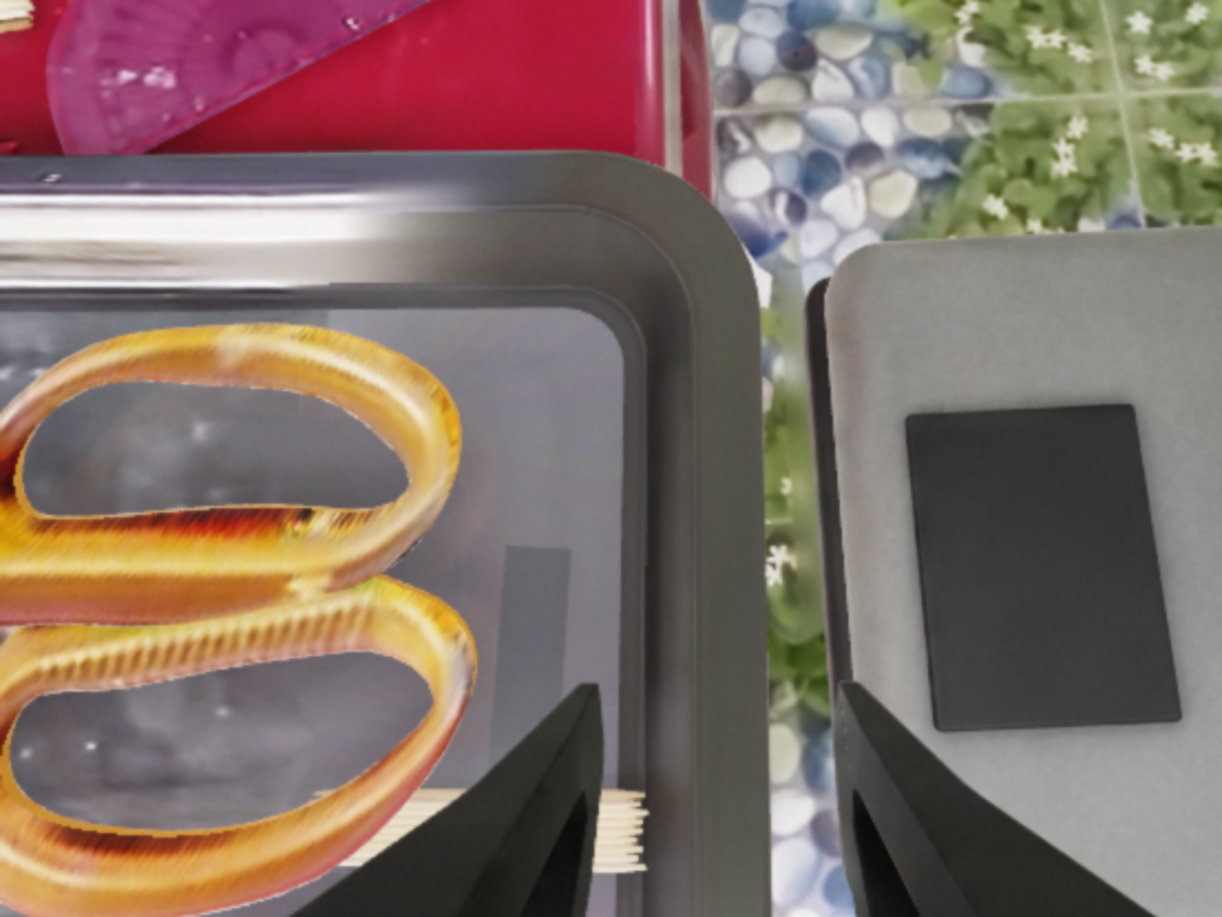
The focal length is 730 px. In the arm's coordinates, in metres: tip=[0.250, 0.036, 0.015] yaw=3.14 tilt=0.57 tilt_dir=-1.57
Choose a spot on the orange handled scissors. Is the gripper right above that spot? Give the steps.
Orange handled scissors: at (312, 599)
Where the gripper would land: (719, 695)
Offset right in the image ≈ -0.075 m
Offset up in the image ≈ 0.017 m
Image right, in the arm's axes = (cos(yaw), sin(yaw)) = (cos(3.14), sin(3.14)) = (-1.000, 0.002)
Image up, in the arm's axes = (-sin(yaw), cos(yaw)) = (-0.002, -1.000)
Move = offset right × image right + offset up × image up = -0.075 × (-1.000, 0.002) + 0.017 × (-0.002, -1.000) = (0.075, -0.017) m
New position = tip + move = (0.250, 0.036) + (0.075, -0.017) = (0.325, 0.019) m
Distance to move = √(0.075² + (-0.017)²) = 0.077 m
Lined up (within 0.02 m)? 0.077 ≥ 0.02, so no
